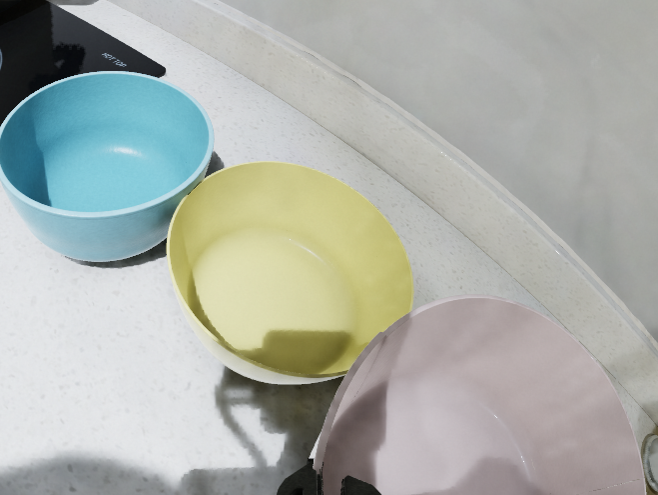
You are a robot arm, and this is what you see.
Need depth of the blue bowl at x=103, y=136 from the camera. 24.3 cm
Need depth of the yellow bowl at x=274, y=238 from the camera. 25.5 cm
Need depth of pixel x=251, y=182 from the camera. 22.8 cm
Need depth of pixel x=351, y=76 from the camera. 31.8 cm
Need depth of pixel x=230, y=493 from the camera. 16.7 cm
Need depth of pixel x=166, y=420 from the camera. 17.6 cm
